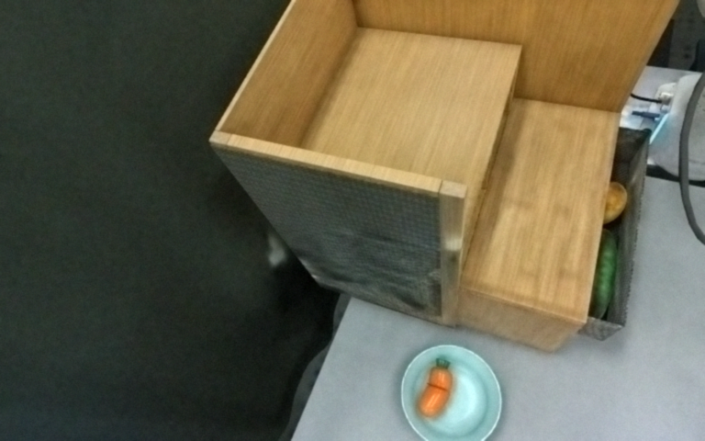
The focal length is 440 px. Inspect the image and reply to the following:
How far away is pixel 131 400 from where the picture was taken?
1.779ft

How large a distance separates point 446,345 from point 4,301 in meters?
0.494

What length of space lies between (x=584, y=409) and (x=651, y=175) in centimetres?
136.7

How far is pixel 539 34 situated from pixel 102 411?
2.189 ft

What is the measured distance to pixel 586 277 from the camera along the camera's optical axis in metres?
0.488

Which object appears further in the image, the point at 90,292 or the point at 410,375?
the point at 410,375

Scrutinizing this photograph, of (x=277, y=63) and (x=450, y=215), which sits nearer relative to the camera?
(x=450, y=215)

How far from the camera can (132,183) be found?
433 mm

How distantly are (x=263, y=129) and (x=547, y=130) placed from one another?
0.373m

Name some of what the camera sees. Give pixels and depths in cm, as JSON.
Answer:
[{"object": "orange carrot toy", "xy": [437, 379], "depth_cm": 59.9}]

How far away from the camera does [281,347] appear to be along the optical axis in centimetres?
93.6

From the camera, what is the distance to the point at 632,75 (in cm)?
51.9

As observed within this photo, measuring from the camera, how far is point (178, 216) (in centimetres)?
50.2

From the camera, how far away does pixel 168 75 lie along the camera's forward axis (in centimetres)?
46.1

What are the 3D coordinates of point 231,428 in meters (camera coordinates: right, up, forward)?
(-0.223, -0.384, 0.815)

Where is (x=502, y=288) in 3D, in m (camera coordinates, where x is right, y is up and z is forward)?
(0.170, -0.078, 0.499)

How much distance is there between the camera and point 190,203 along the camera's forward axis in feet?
1.674

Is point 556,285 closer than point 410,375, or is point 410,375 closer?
point 556,285
